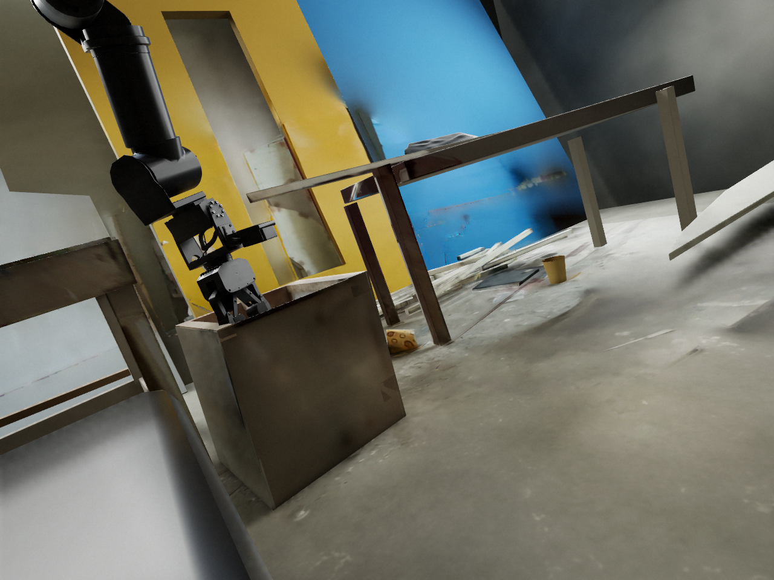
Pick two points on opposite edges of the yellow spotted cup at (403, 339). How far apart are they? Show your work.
True span ≈ 8.7 cm
Endpoints: (387, 342), (416, 338)
Apparent span = √((416 − 387)² + (342 − 338)²) = 29 px
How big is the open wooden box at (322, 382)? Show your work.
True span ≈ 40.7 cm
Endpoints: (206, 421), (391, 360)
Apparent span = √((391 − 206)² + (421 − 360)²) = 195 px
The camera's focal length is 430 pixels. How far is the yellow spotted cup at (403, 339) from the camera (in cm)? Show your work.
Depth = focal length × true span ÷ apparent span = 430 × 8.7 ÷ 29 = 129.0 cm
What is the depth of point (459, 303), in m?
1.676
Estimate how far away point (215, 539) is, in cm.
26.2
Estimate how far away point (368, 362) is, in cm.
85.1
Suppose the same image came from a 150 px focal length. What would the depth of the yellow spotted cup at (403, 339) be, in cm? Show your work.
Depth = focal length × true span ÷ apparent span = 150 × 8.7 ÷ 29 = 45.0 cm
